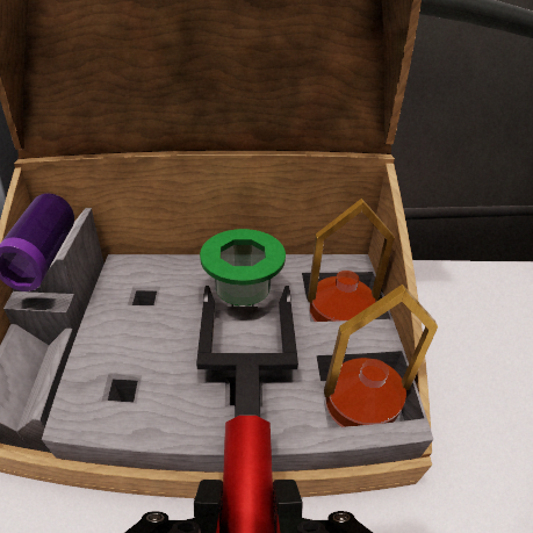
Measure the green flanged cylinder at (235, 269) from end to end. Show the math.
Actual span ~ 4.2 cm
Endpoints: (220, 297), (256, 231)
Apparent span = sqrt((256 - 220)**2 + (297 - 231)**2) = 75 px
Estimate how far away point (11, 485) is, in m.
0.16
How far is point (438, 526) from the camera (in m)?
0.15
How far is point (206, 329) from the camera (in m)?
0.19
